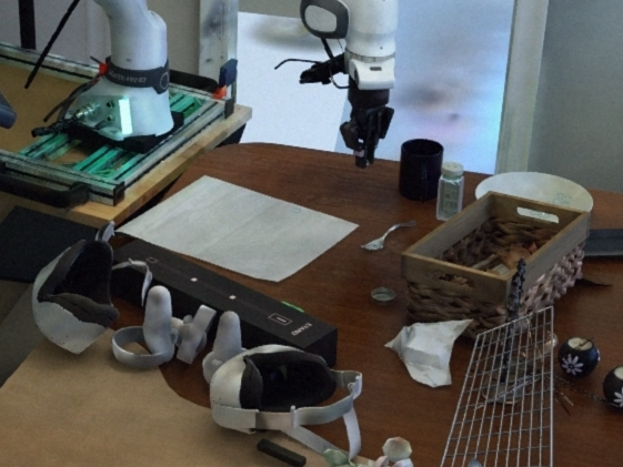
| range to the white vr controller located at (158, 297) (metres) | 2.3 |
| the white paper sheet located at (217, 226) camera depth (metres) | 2.8 |
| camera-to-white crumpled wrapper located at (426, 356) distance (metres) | 2.4 |
